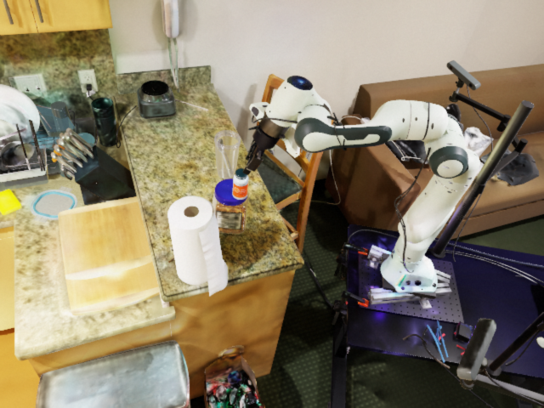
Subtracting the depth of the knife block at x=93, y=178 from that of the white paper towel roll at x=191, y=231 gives -1.4 ft.
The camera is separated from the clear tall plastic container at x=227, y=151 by 5.7 ft.
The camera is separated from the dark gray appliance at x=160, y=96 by 6.6 ft.
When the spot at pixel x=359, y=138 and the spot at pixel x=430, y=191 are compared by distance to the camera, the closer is the spot at pixel x=359, y=138.
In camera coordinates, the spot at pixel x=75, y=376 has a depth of 5.0 ft.
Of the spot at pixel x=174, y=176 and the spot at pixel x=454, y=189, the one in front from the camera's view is the spot at pixel x=454, y=189.
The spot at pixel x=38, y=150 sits 5.7 ft from the camera.
